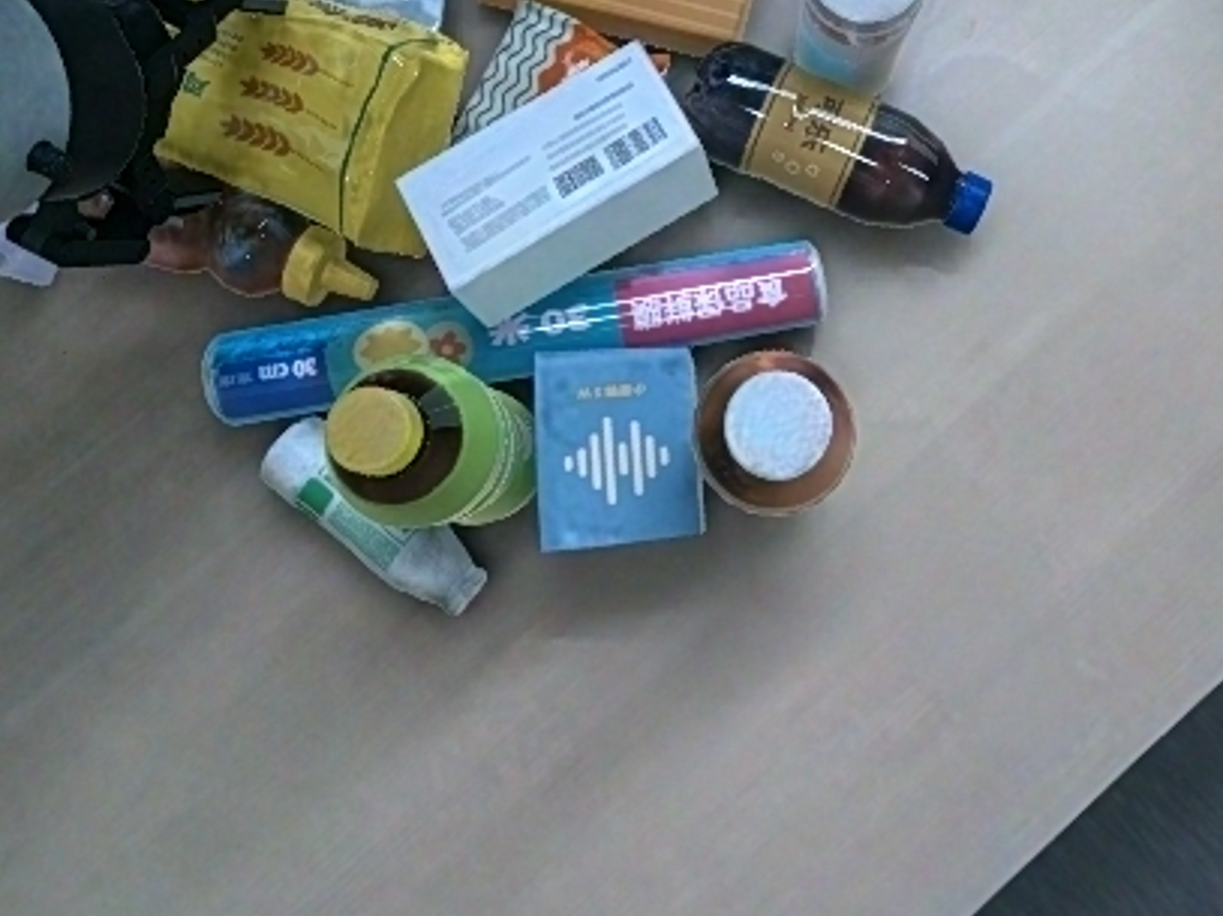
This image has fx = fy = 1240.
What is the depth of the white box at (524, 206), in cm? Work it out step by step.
Actual size ≈ 12.5 cm
Endpoints: (432, 260), (682, 114)
Size in the image = √((682 − 432)² + (260 − 114)²) = 290 px
Depth = focal length × actual size / size in the image = 1240 × 12.5 / 290 = 53.4 cm
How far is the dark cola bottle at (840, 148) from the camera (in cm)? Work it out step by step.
Actual size ≈ 13.7 cm
Endpoints: (694, 86), (956, 198)
Size in the image = √((956 − 694)² + (198 − 86)²) = 285 px
Depth = focal length × actual size / size in the image = 1240 × 13.7 / 285 = 59.6 cm
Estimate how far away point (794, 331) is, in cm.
62.4
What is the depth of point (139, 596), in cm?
60.6
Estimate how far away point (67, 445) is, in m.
0.619
